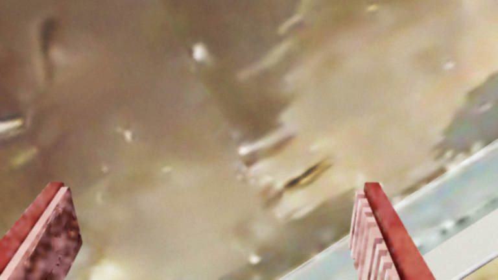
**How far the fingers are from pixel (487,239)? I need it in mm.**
154

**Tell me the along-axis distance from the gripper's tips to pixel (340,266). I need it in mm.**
71

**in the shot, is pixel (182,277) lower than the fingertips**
yes

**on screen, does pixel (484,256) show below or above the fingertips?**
below

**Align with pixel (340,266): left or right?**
right

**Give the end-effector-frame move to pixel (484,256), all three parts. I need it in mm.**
right 120 / down 64 / forward 51

